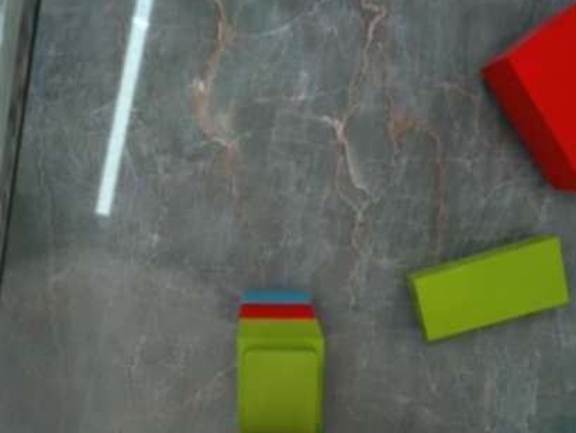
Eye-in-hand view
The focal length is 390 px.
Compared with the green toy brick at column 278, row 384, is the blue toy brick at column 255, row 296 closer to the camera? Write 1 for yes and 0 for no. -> 0
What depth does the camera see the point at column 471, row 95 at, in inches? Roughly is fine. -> ~7 inches.
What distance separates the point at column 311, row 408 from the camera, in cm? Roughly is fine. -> ~13 centimeters.
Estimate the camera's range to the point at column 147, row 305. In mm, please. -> ~188 millimeters.
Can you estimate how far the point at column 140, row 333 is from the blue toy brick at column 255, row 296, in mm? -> ~67 millimeters.
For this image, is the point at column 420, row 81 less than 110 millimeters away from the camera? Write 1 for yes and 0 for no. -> 0
